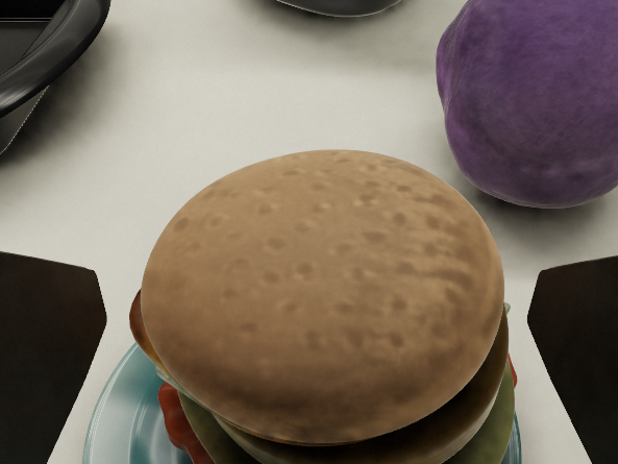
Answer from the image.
Question: Pixel (306,143) nearer to the lens than the toy hamburger seen at (330,376)?
[A] No
[B] Yes
Answer: [A] No

Question: What's the depth to pixel (395,296)?
[A] 10.2 centimetres
[B] 20.4 centimetres
Answer: [A] 10.2 centimetres

Question: Is it more than 10 centimetres from the camera to pixel (50,132)?
[A] Yes
[B] No
Answer: [A] Yes

Question: Estimate the extra distance from the camera to pixel (503,65) compared with pixel (4,411).
[A] 21.3 centimetres
[B] 10.3 centimetres
Answer: [B] 10.3 centimetres

Question: Estimate the real-world distance between pixel (395,296) and the toy hamburger seen at (330,376). In cm, please.
Answer: 1.7 centimetres.

Question: Camera-to-pixel (577,149) range?
[A] 17.2 centimetres
[B] 28.5 centimetres
[C] 10.4 centimetres
Answer: [A] 17.2 centimetres

